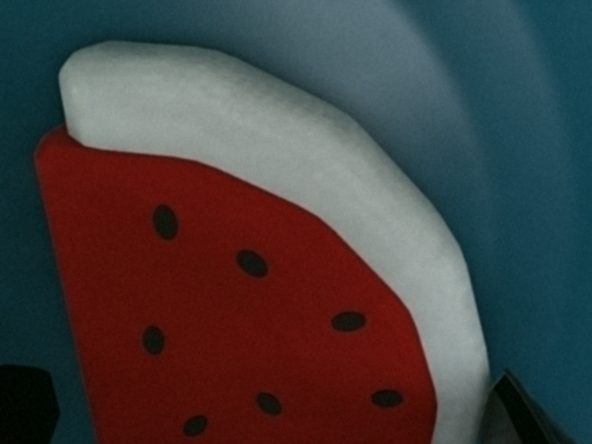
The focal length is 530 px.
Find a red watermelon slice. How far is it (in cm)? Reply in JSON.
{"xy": [252, 195], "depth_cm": 8.0}
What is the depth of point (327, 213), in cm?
8.3
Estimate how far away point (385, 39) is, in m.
0.099
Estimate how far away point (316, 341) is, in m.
0.091
